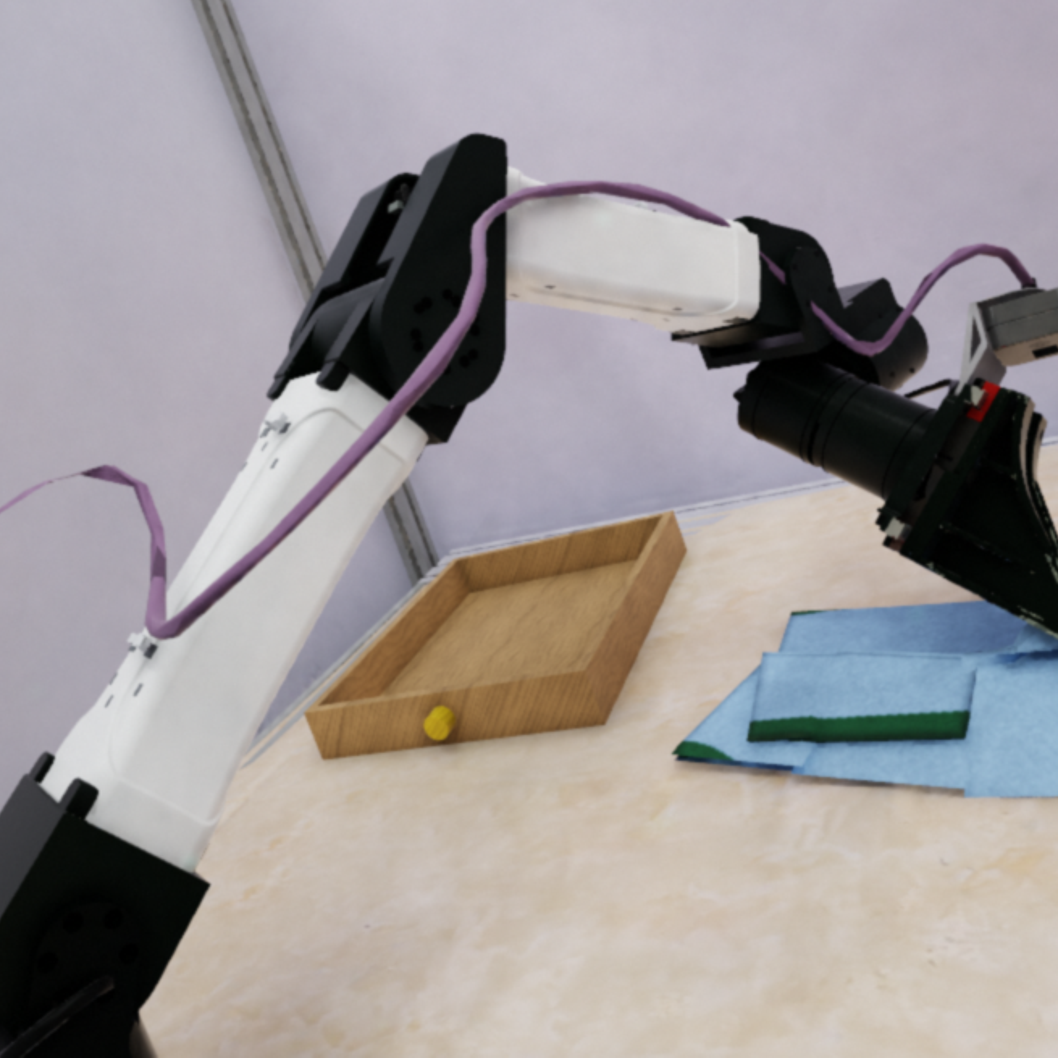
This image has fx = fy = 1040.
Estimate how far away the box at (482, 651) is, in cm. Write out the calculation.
Real span ≈ 25.4 cm
Edge pixels: (331, 685), (657, 613)
Span in the image = √((657 − 331)² + (685 − 613)²) = 334 px
Distance = focal length × real span ÷ span in the image = 1040 × 25.4 ÷ 334 = 79.1 cm
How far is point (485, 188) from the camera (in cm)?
45.8
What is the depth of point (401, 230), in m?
0.453
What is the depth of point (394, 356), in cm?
42.6
